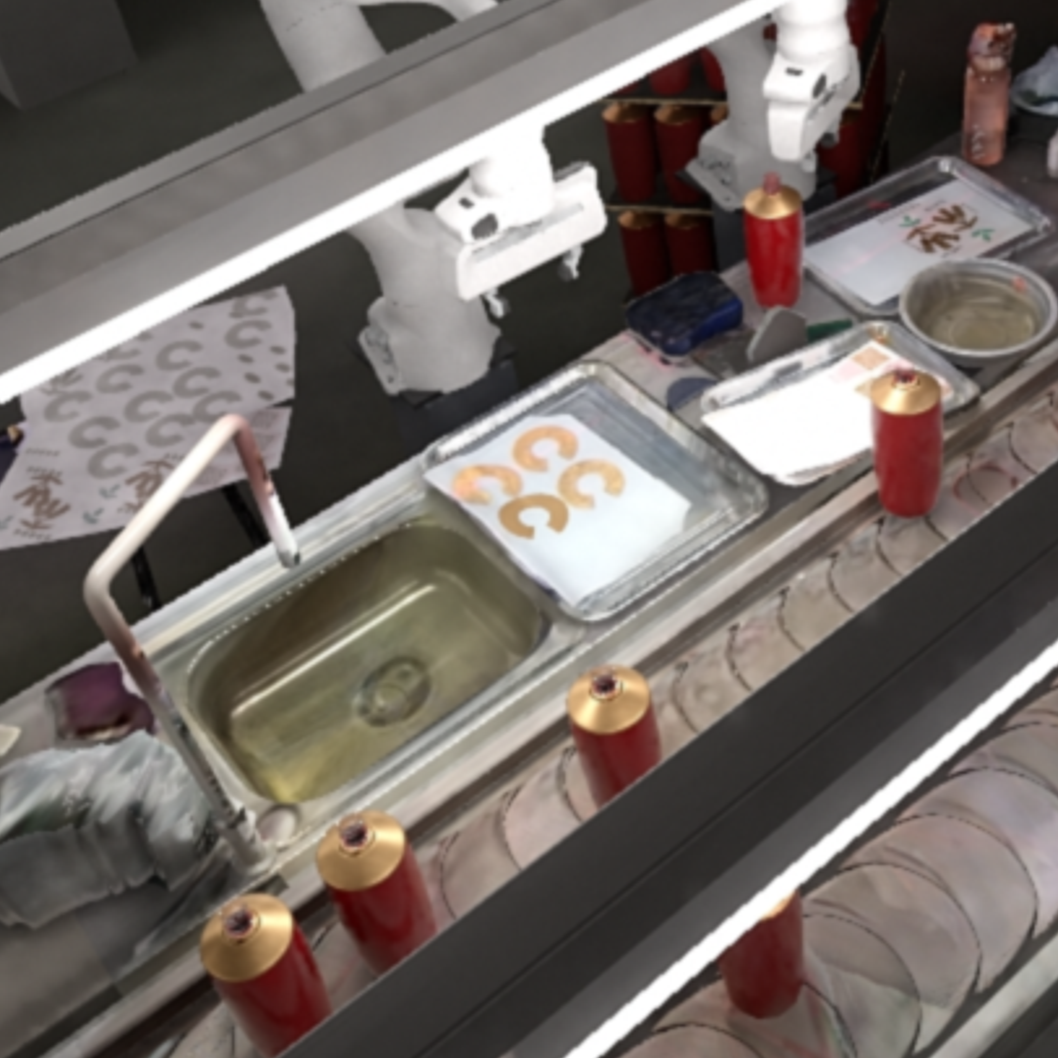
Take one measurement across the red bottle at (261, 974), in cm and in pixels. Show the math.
Actual size ≈ 7.9 cm
Edges: (219, 996), (309, 950)
Size in the image = sqrt((309 - 219)^2 + (996 - 950)^2) = 101 px
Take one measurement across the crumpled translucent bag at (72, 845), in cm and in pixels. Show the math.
Actual size ≈ 16.1 cm
Edges: (46, 750), (88, 901)
Size in the image = sqrt((88 - 46)^2 + (901 - 750)^2) = 157 px
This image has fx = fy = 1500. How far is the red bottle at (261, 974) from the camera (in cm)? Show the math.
Distance from the camera = focal length * actual size / size in the image = 1500 * 7.9 / 101 = 117.3 cm
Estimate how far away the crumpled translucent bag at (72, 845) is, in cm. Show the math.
Distance from the camera = focal length * actual size / size in the image = 1500 * 16.1 / 157 = 153.8 cm
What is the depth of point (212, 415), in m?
2.461
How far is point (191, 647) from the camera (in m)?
1.756
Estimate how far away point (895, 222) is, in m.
2.233
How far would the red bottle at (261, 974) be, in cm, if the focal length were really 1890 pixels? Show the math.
Distance from the camera = focal length * actual size / size in the image = 1890 * 7.9 / 101 = 147.8 cm
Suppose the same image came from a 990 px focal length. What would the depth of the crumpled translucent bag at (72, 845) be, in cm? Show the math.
Distance from the camera = focal length * actual size / size in the image = 990 * 16.1 / 157 = 101.5 cm
